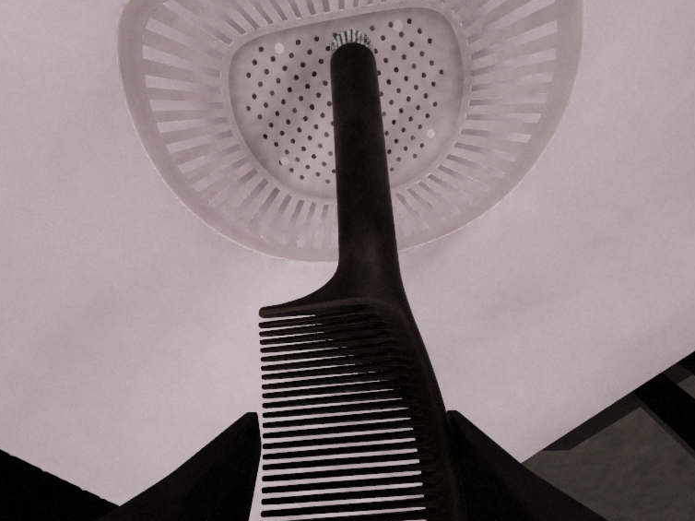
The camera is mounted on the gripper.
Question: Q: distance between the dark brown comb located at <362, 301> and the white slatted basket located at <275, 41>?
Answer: 150 millimeters.

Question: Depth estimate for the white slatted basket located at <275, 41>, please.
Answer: 190 millimeters.

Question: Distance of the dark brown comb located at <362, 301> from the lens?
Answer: 107 millimeters.

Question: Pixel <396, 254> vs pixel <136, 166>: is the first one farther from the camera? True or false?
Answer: False.

